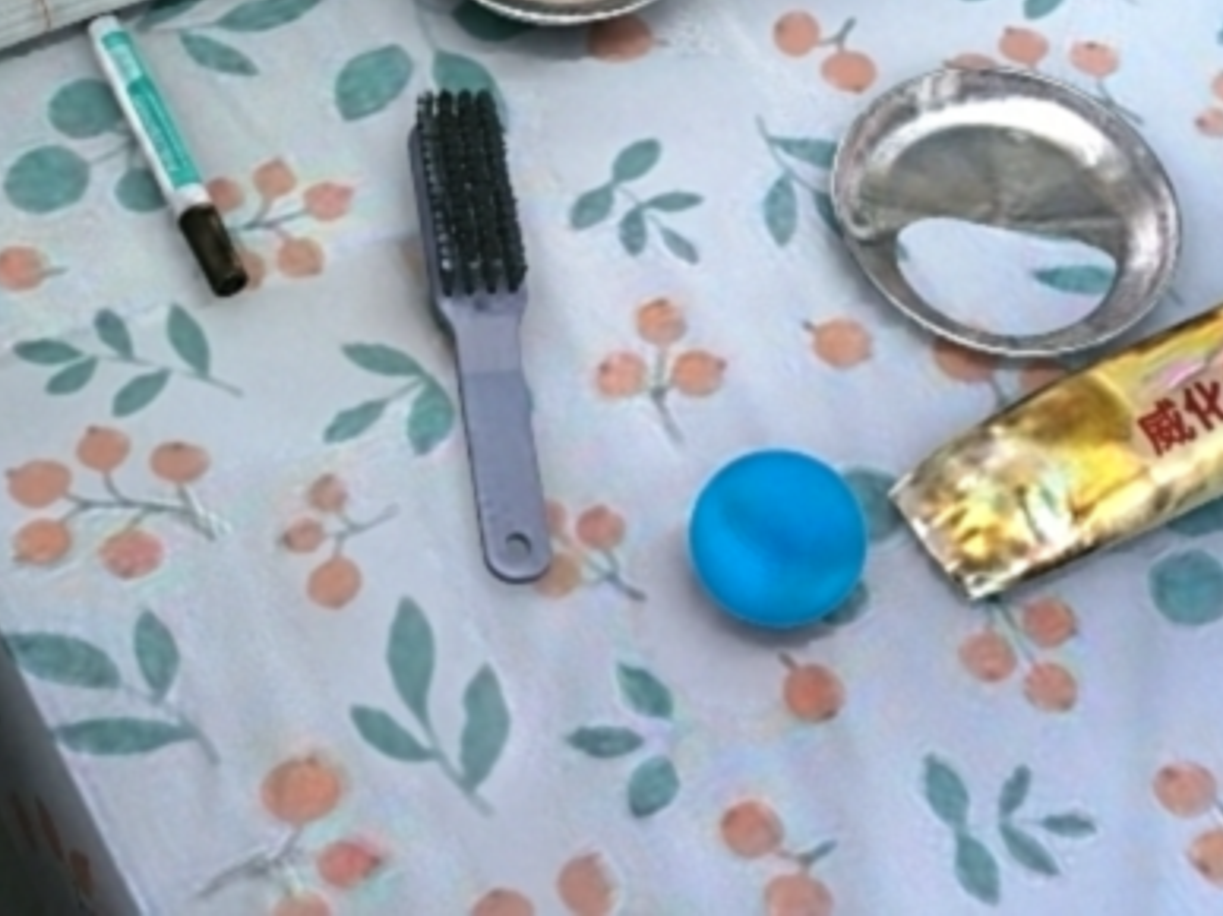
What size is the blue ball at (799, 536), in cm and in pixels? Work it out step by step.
Actual span ≈ 6.2 cm
Opposite edges: (689, 536), (868, 536)
Apparent span = 868 - 689 = 179 px
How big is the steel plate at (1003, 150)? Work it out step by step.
Actual span ≈ 13.6 cm
Opposite edges: (835, 211), (1177, 211)
Apparent span = 1177 - 835 = 342 px
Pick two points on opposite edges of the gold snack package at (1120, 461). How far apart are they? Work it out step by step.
Actual span ≈ 6.4 cm
Opposite edges: (1078, 369), (1151, 527)
Apparent span = √((1151 - 1078)² + (527 - 369)²) = 174 px
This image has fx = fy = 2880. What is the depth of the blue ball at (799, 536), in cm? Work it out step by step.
Distance from the camera = focal length × actual span / apparent span = 2880 × 6.2 / 179 = 99.8 cm
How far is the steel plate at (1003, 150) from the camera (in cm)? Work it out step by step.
Distance from the camera = focal length × actual span / apparent span = 2880 × 13.6 / 342 = 114.5 cm
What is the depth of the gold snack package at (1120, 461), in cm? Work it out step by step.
Distance from the camera = focal length × actual span / apparent span = 2880 × 6.4 / 174 = 105.9 cm
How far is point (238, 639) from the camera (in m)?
1.029
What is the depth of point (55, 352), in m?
1.096
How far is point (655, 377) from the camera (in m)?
1.099
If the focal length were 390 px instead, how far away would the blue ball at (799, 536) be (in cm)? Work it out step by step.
Distance from the camera = focal length × actual span / apparent span = 390 × 6.2 / 179 = 13.5 cm
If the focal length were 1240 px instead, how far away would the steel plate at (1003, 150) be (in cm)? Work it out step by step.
Distance from the camera = focal length × actual span / apparent span = 1240 × 13.6 / 342 = 49.3 cm
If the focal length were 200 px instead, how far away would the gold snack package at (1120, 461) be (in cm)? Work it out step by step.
Distance from the camera = focal length × actual span / apparent span = 200 × 6.4 / 174 = 7.4 cm
